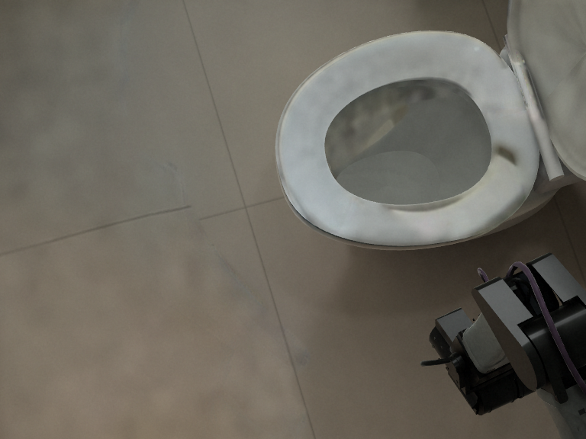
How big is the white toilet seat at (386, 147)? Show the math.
Physical size ~ 43.5 cm
Edges: (280, 178), (526, 108)
Size in the image = sqrt((526 - 280)**2 + (178 - 108)**2) = 256 px
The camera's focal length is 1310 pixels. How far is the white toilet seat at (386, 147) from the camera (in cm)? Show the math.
Depth = focal length * physical size / size in the image = 1310 * 43.5 / 256 = 222.6 cm
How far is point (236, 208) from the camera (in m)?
2.552
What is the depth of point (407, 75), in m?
2.206
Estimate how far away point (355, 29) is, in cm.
267.6
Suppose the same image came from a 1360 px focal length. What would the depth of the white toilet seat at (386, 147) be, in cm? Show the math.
Depth = focal length * physical size / size in the image = 1360 * 43.5 / 256 = 231.1 cm
